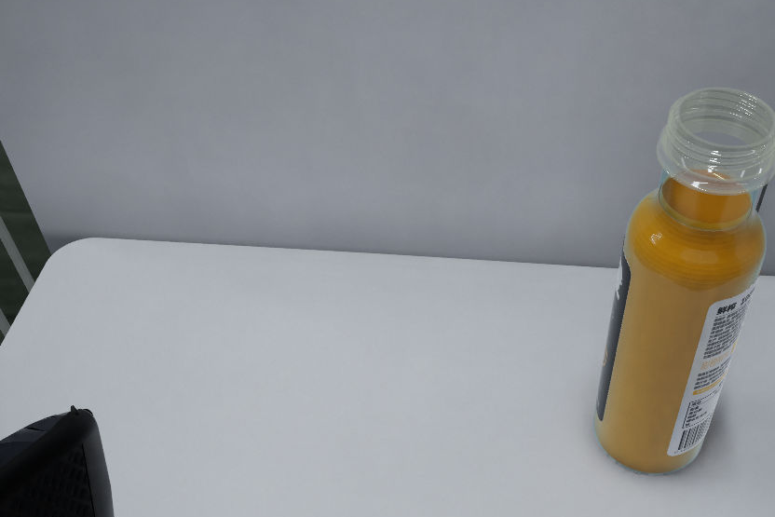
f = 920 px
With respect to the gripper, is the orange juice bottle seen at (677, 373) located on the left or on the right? right
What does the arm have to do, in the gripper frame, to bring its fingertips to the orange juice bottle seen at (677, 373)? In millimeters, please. right 77 / down 105 / forward 235
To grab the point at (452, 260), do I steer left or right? left
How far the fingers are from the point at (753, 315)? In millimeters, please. 411
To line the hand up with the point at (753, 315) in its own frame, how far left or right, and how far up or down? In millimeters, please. right 146 / down 133
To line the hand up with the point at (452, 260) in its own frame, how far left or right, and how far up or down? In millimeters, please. left 19 / down 114
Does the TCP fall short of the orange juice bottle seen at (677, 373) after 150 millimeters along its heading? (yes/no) yes
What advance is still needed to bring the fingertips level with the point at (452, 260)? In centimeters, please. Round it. 40
